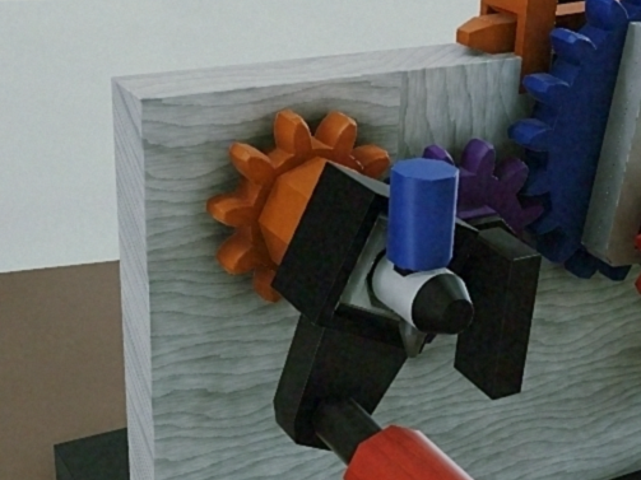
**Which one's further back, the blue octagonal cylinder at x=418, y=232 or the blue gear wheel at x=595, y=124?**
The blue gear wheel, I'd say.

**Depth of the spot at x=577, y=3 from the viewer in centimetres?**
I'd estimate 38.5 cm.

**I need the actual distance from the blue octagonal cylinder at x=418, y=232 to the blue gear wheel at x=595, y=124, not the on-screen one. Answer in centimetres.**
Roughly 12.1 cm in a straight line.

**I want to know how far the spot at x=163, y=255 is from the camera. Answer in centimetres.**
Roughly 32.6 cm from the viewpoint.

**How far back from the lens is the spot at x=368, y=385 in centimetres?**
Roughly 30.0 cm.

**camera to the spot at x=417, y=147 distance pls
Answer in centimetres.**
It's roughly 35.5 cm from the lens.

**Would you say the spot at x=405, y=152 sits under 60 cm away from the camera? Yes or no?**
yes

